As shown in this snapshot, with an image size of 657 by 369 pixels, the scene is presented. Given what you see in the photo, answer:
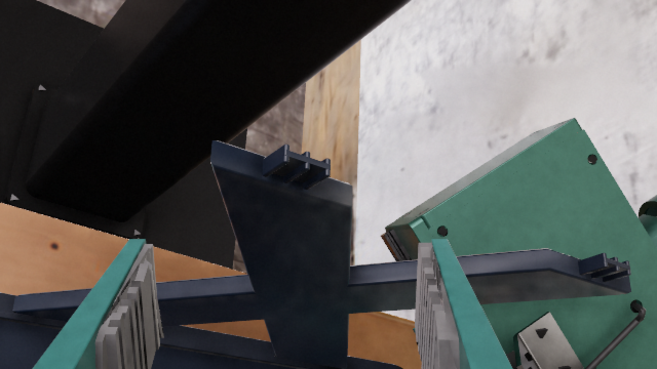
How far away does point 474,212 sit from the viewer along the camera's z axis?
0.320 metres

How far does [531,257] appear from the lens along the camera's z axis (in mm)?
237

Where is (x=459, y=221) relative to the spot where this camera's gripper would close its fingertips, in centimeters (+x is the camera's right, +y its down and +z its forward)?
(6.3, -1.0, 12.3)

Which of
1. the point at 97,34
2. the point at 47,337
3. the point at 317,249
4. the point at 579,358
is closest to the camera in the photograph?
the point at 317,249

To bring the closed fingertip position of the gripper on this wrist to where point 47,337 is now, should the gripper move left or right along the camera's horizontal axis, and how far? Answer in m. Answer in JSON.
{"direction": "left", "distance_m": 0.097}

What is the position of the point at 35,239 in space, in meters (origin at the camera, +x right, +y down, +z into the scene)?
(-0.179, 0.034, 0.478)

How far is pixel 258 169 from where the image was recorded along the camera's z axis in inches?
7.15

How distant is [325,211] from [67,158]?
2.405 ft

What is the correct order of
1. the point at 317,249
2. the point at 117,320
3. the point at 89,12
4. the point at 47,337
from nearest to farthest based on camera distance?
the point at 117,320, the point at 317,249, the point at 47,337, the point at 89,12

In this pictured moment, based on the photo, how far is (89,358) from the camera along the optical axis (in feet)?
0.484

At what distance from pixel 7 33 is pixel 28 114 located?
12.3cm

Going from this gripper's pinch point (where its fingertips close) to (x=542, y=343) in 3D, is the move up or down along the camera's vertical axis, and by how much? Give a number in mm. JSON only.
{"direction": "down", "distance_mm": 40}

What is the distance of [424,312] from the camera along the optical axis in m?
0.177

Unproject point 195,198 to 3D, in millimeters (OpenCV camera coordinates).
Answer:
(-190, 20, 1115)

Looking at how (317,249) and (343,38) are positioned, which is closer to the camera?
(317,249)

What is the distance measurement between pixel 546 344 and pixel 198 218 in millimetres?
834

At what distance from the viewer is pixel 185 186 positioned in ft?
3.650

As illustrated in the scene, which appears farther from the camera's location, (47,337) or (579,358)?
(579,358)

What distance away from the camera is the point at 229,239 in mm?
1125

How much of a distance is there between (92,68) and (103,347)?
2.444 ft

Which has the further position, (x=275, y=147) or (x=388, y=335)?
(x=275, y=147)

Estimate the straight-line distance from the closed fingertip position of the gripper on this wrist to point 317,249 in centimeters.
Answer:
2.8

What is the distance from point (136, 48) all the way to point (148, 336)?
1.917 feet

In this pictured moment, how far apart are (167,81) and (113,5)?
38.20 inches

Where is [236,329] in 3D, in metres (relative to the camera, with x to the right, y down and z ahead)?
(-0.063, 0.100, 0.539)

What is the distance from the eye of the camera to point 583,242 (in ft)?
1.073

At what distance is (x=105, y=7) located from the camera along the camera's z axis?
1592mm
